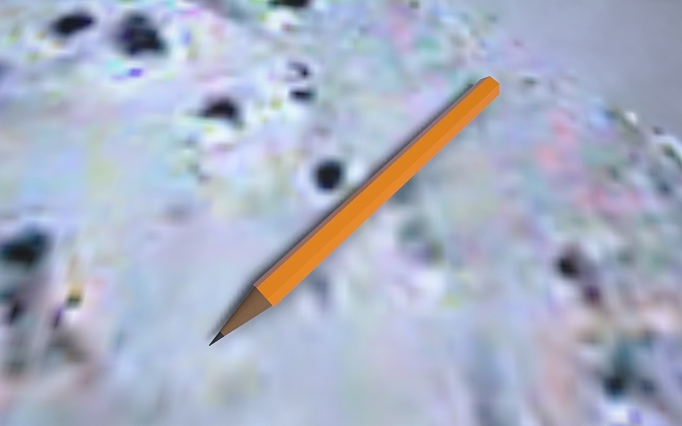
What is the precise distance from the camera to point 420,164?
0.380ft

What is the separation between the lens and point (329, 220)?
0.350ft

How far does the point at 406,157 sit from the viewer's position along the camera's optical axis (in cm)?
11.4

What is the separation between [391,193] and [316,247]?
2.7 cm

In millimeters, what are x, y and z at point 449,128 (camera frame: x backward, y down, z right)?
(-118, -25, 32)

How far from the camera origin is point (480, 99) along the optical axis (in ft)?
0.403

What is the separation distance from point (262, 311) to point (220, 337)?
11 millimetres

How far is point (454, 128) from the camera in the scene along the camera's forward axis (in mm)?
120

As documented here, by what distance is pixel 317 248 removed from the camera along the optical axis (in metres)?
0.103

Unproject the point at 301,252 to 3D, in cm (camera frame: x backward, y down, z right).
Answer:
(-10.2, 1.0, -1.0)

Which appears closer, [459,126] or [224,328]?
[224,328]

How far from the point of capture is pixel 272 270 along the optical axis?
0.334ft

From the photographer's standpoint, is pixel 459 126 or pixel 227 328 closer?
pixel 227 328

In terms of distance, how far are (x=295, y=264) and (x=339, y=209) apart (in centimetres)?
1.9

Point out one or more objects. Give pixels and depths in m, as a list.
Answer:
- orange pencil [287,272]: 0.100 m

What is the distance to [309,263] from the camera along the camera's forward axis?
10.2 cm
